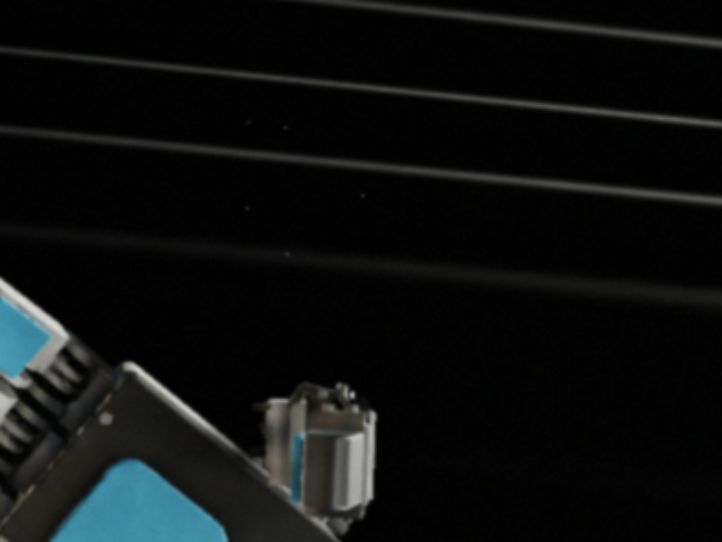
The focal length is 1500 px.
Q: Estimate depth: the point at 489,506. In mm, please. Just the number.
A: 1736
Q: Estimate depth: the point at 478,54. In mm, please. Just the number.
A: 1905
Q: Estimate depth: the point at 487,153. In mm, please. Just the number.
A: 1904
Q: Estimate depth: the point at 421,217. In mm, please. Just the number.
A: 1844
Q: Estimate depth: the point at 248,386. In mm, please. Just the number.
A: 1774
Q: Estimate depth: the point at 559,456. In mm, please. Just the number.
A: 1813
